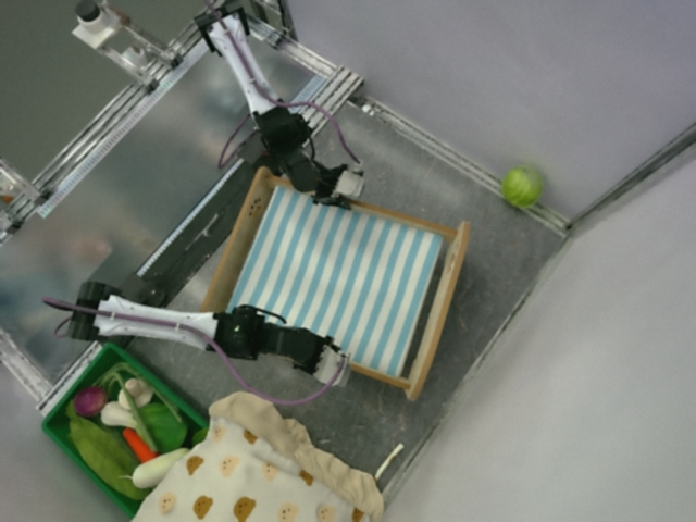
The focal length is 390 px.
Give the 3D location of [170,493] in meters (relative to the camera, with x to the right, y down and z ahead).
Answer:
(-0.354, 0.463, 0.778)

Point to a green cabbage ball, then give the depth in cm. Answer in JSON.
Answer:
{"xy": [522, 182], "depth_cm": 94.4}

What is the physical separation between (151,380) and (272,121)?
2.162 ft

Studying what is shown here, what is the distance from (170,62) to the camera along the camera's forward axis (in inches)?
48.66

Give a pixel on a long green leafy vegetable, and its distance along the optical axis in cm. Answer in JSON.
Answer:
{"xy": [109, 451], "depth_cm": 89.2}

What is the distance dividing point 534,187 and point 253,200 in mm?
674

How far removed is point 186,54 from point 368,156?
0.69m

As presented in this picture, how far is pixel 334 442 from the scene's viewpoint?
912 mm

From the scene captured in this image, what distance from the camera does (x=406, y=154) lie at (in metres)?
1.08

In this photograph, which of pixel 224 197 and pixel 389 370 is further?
pixel 224 197

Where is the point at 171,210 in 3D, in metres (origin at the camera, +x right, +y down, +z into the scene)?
(-0.498, -0.142, 1.100)

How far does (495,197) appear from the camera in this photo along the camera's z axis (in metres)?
1.03

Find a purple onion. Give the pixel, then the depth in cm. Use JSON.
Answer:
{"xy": [92, 396], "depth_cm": 91.2}

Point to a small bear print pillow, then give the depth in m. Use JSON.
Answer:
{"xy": [301, 431], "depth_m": 0.912}

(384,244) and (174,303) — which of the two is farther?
(174,303)

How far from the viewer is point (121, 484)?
2.872 ft

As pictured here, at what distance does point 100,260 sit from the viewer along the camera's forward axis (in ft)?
3.54

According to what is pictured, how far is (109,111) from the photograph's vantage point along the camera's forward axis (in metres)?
1.21

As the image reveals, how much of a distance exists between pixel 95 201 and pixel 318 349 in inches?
33.27

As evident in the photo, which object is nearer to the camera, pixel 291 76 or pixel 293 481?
pixel 293 481

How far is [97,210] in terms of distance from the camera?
3.676 feet
